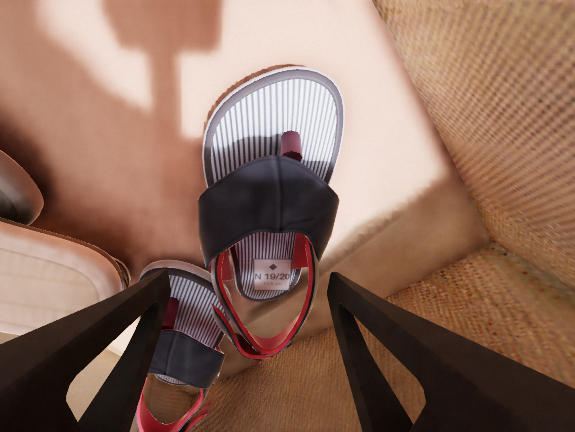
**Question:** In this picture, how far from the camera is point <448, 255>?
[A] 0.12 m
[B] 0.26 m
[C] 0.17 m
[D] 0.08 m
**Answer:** C

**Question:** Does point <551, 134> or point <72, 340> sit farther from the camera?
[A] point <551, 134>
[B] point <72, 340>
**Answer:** A

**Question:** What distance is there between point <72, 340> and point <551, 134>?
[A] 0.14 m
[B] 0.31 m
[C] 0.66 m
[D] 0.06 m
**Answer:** A

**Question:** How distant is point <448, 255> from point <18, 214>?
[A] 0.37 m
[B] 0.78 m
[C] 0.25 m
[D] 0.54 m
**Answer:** C

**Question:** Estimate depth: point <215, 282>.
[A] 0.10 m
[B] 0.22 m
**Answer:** A

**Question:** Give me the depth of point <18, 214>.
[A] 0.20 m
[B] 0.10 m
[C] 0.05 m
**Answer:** B

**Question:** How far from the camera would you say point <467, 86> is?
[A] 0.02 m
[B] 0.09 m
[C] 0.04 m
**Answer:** B

